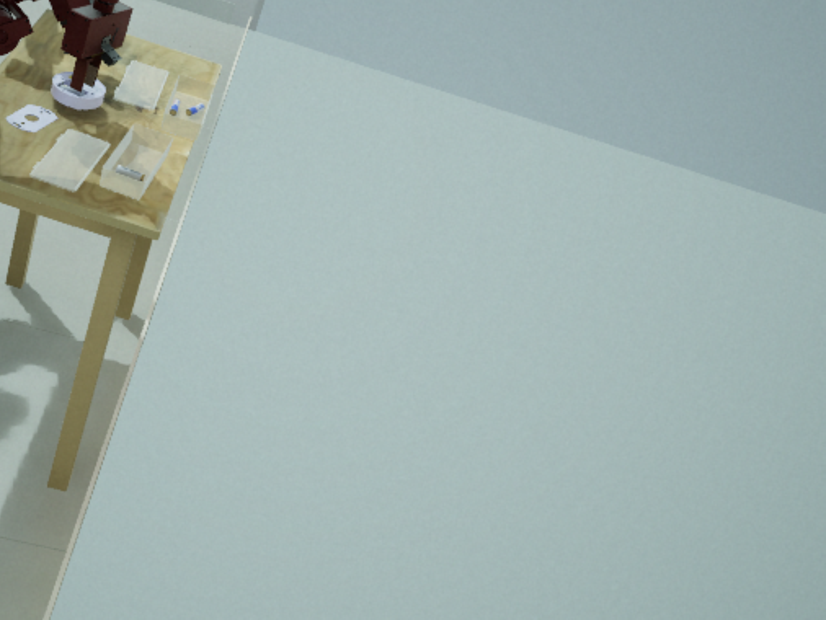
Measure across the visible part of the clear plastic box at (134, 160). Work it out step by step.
Real size ≈ 8.7 cm
Edge pixels: (116, 148), (156, 174)
Size in the image = √((156 - 116)² + (174 - 148)²) = 48 px
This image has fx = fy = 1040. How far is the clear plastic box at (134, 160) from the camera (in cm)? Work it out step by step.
Distance from the camera = focal length · real size / size in the image = 1040 · 8.7 / 48 = 188.5 cm
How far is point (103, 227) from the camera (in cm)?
174.5
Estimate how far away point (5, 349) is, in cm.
235.2
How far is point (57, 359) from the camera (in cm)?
237.8
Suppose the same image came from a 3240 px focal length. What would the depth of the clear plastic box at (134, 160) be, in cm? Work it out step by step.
Distance from the camera = focal length · real size / size in the image = 3240 · 8.7 / 48 = 587.2 cm
